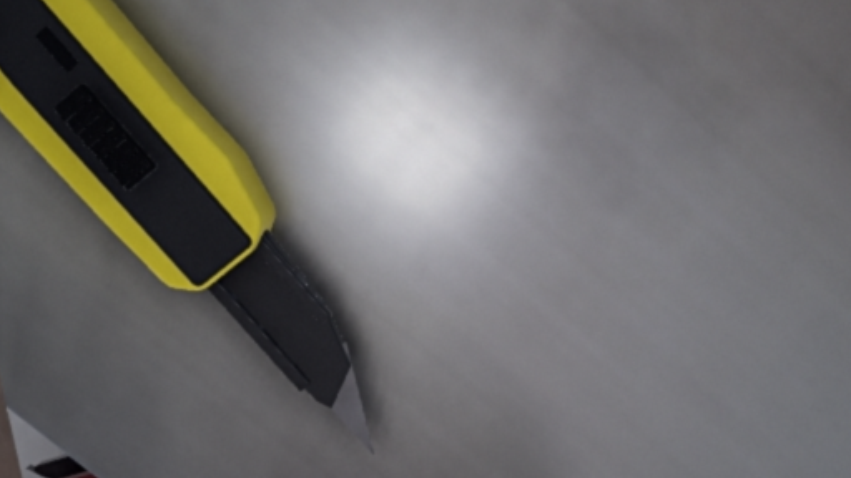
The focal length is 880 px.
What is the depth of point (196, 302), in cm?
24.2
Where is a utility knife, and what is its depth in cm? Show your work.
Location: (180, 193)
Edges: (88, 205), (212, 116)
Size in the image = √((212 - 88)² + (205 - 116)²) = 153 px
True size ≈ 3.8 cm
Depth = focal length × true size / size in the image = 880 × 3.8 / 153 = 21.9 cm
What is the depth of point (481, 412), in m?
0.249
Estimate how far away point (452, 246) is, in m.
0.237
